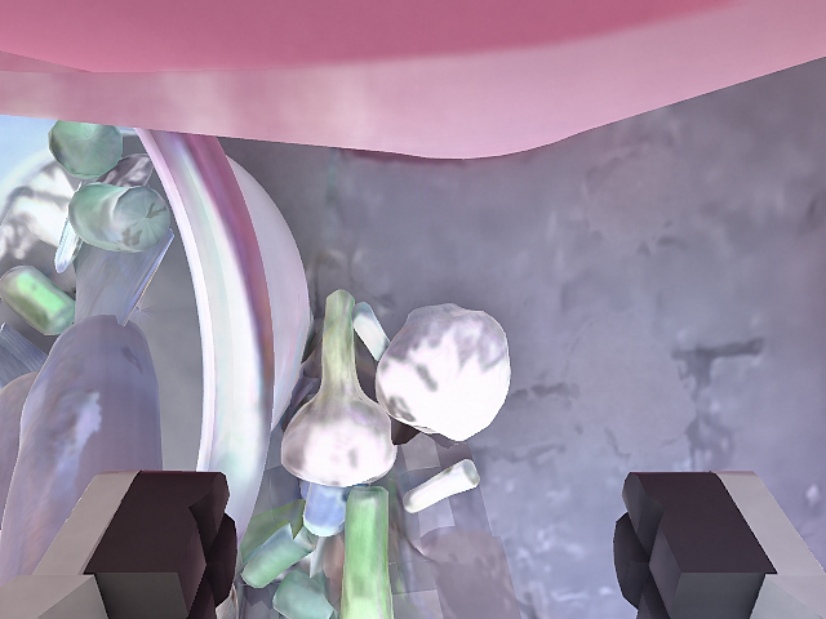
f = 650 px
Looking at the gripper, is the point at (x=318, y=408) off to its left or its right?
1: right
2: left
-> 2
What distance is the cut stalk near (x=146, y=217) from the robot's fingertips?
1: 14 centimetres
2: 7 centimetres
-> 1
Does the TCP fall short of the trimmed garlic bulb near (x=456, y=348) after 31 centimetres along its heading?
1: Yes
2: No
-> 2
Tell me how far into the scene the point at (x=467, y=404) sits, measured from the camera.
1: 47 centimetres
2: 22 centimetres
-> 2
Gripper pointing at the trimmed garlic bulb near (x=456, y=348) with under 4 centimetres of offset from its axis?
1: No
2: Yes
-> 1
